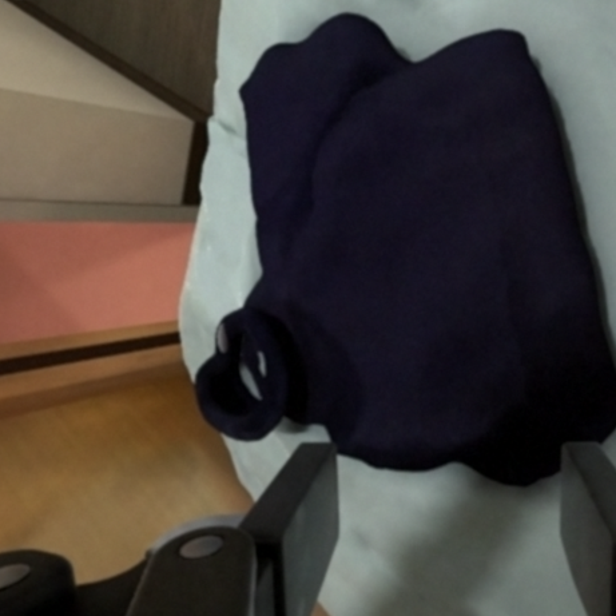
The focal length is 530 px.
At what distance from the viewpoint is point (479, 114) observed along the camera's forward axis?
0.648 ft

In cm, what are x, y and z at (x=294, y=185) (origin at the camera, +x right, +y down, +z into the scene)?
(0.0, -6.1, 28.7)

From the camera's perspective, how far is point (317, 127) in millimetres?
271

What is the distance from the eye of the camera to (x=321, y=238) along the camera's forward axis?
10.71 inches

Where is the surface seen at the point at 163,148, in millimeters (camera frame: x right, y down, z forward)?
(-346, -425, 1648)

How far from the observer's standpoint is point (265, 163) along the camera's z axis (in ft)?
0.982

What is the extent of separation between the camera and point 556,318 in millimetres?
180

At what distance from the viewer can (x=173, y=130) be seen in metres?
1.636

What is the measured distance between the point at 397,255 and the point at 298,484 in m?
0.166

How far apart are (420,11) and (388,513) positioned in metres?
0.259

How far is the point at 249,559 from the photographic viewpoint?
64 mm

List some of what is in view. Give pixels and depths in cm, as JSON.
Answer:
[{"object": "dark navy garment", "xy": [422, 286], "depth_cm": 22.9}]

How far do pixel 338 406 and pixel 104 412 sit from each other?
0.256 m

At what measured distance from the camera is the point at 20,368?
1.505 feet

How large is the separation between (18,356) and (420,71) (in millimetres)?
381
